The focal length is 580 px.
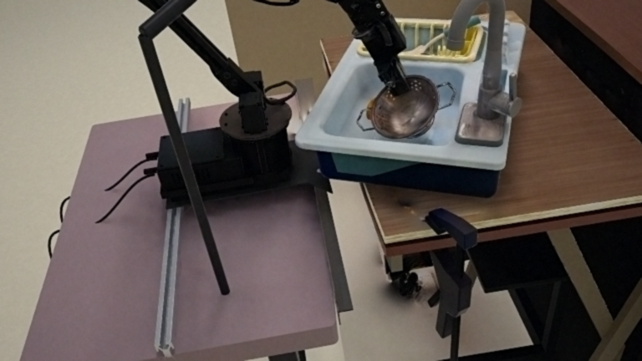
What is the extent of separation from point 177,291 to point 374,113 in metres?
0.357

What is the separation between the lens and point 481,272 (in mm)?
1160

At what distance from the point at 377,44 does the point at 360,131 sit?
149 millimetres

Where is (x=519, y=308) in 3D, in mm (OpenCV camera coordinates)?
(487, 315, 1435)

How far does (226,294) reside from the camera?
748 mm

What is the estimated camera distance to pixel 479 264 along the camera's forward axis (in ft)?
3.863

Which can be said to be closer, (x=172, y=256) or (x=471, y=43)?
(x=172, y=256)

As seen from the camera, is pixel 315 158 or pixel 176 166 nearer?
pixel 176 166

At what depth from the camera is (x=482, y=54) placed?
89.4 cm

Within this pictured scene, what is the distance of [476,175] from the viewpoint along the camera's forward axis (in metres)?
0.734

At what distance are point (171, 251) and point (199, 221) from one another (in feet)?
0.520

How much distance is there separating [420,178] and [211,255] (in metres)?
0.285

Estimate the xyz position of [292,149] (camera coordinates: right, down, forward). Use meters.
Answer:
(-0.046, -0.049, 0.934)

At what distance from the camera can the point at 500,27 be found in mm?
675

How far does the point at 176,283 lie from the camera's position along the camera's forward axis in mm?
747

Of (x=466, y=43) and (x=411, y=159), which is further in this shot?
(x=466, y=43)

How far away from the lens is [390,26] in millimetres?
751
